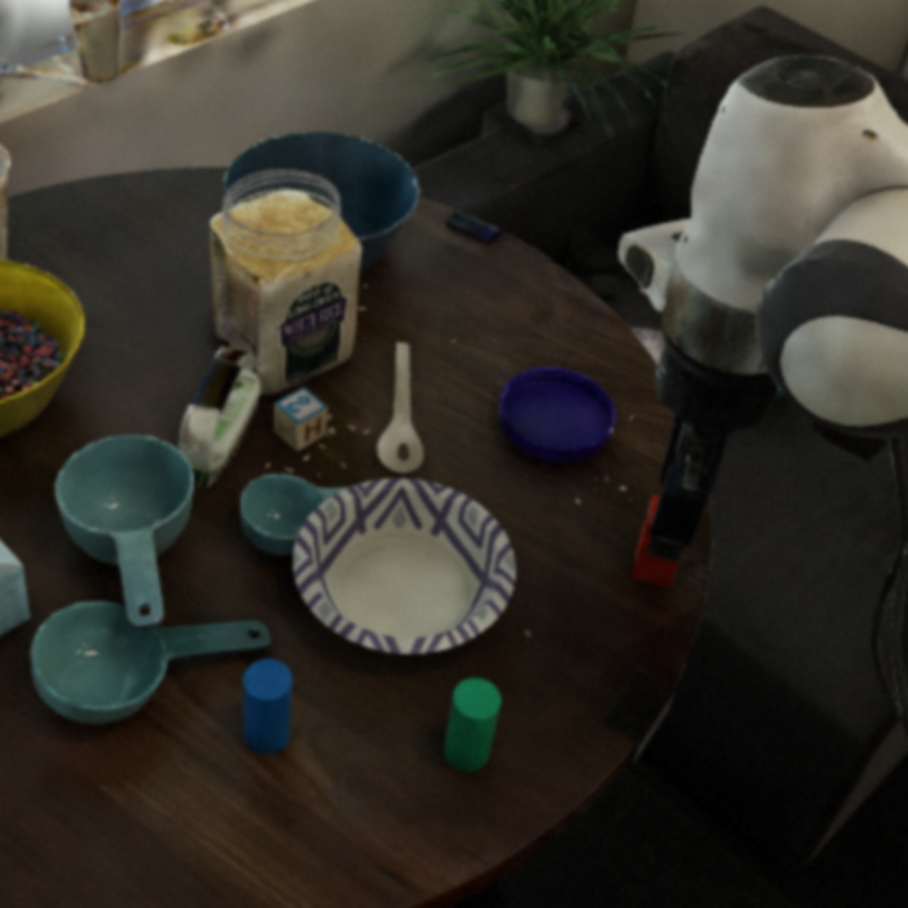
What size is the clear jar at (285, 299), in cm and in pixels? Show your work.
Actual span ≈ 17.4 cm
Edges: (283, 169), (287, 387)
Apparent span = sqrt((287 - 283)^2 + (387 - 169)^2) = 218 px
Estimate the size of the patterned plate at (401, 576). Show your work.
Actual span ≈ 15.2 cm
Edges: (293, 566), (515, 566)
Apparent span = 515 - 293 = 222 px
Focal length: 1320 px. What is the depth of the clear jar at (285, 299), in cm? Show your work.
Depth = focal length * actual span / apparent span = 1320 * 17.4 / 218 = 105.4 cm
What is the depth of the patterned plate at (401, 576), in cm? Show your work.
Depth = focal length * actual span / apparent span = 1320 * 15.2 / 222 = 90.4 cm
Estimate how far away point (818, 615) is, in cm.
174.5
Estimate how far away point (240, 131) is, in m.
2.041
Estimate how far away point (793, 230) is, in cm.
71.1
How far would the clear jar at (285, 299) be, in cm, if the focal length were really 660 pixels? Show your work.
Depth = focal length * actual span / apparent span = 660 * 17.4 / 218 = 52.7 cm
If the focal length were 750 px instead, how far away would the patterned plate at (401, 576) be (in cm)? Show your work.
Depth = focal length * actual span / apparent span = 750 * 15.2 / 222 = 51.4 cm
